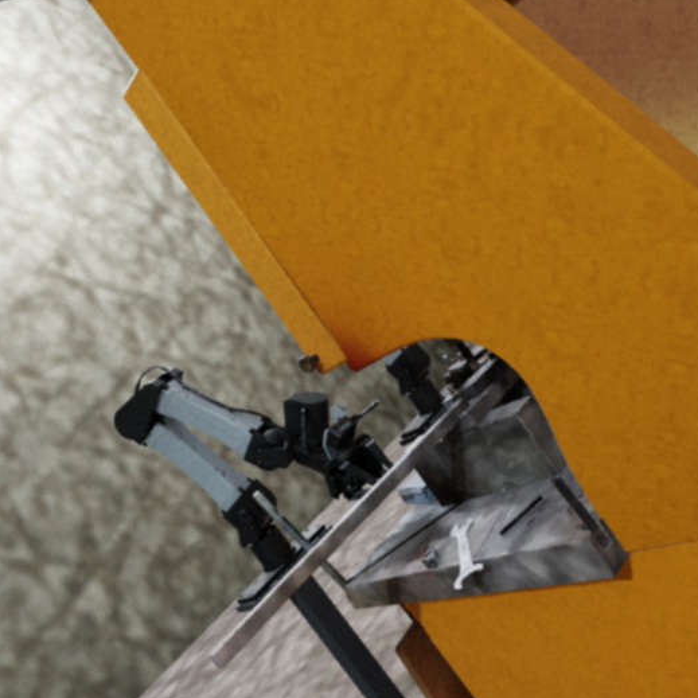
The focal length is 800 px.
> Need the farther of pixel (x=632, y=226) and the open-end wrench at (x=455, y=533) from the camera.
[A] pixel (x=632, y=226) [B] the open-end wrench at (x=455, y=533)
[B]
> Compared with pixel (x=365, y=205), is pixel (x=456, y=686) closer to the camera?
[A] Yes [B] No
[B]
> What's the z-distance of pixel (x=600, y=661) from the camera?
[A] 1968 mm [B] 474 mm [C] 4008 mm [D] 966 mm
[D]
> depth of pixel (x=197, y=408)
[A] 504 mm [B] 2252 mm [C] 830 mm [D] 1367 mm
[D]
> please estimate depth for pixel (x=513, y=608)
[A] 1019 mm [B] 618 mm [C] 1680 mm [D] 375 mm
[A]
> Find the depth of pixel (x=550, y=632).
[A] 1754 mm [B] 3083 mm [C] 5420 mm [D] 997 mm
[D]
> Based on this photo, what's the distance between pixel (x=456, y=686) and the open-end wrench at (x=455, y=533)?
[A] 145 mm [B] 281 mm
[B]
